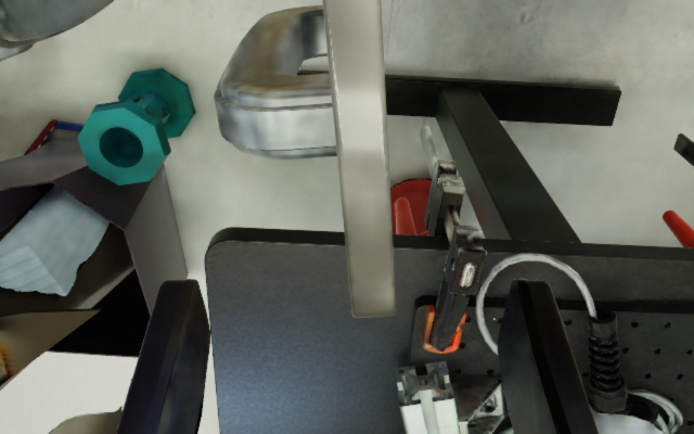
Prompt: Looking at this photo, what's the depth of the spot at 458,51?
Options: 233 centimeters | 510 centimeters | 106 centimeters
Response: 106 centimeters

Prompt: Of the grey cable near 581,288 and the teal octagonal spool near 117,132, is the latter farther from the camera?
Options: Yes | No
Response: Yes

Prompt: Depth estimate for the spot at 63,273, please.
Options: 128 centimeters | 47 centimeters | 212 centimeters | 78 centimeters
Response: 78 centimeters

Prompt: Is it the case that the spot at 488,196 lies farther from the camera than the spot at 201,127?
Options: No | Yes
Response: No

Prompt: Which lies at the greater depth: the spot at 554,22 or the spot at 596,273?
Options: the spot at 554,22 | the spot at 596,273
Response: the spot at 554,22

